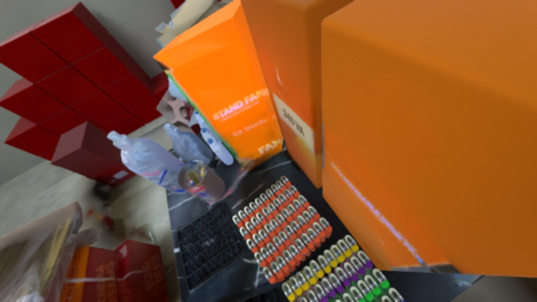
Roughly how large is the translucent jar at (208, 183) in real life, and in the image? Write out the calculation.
Real span ~ 10.8 cm
Endpoints: (181, 169), (223, 192)
Span in pixels = sqrt((223 - 181)**2 + (192 - 169)**2) = 48 px
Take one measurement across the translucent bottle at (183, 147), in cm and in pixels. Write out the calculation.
Real span ~ 6.4 cm
Endpoints: (177, 154), (196, 135)
Span in pixels = sqrt((196 - 177)**2 + (154 - 135)**2) = 27 px
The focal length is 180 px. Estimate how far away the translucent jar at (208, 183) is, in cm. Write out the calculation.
Depth = focal length * real span / span in pixels = 180 * 10.8 / 48 = 40.5 cm
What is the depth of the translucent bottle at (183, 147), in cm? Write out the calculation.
Depth = focal length * real span / span in pixels = 180 * 6.4 / 27 = 42.7 cm
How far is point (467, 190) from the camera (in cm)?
7.7
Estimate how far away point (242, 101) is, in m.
0.304
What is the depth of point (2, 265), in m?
0.616
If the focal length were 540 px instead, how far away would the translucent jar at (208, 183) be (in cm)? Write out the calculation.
Depth = focal length * real span / span in pixels = 540 * 10.8 / 48 = 121.5 cm
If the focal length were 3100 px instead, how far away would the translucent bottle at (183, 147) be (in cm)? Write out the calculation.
Depth = focal length * real span / span in pixels = 3100 * 6.4 / 27 = 734.8 cm
